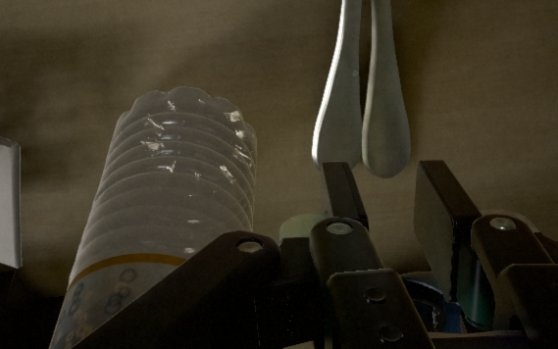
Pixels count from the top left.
Depth estimate for the spot at <490, 347>, please. Answer in cm. Leave out the unit.
Answer:
9.6
Depth estimate for the metal spoon located at <329, 135>, please. Answer in cm. Leave out the unit.
Answer:
28.7
Depth estimate for the spot at <506, 114>, please. Answer in cm. Leave out the unit.
Answer:
28.5
